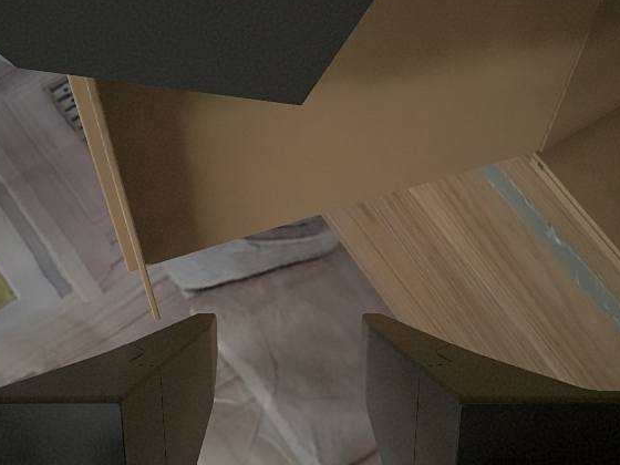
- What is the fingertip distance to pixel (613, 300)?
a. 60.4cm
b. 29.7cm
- b
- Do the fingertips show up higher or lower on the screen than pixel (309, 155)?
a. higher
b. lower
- b
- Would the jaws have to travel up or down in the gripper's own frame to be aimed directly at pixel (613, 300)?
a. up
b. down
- b
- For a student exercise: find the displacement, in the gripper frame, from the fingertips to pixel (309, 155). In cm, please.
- Right by 0.6cm, up by 0.8cm, forward by 8.6cm.
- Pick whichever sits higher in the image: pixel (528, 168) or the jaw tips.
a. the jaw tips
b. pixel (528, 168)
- b
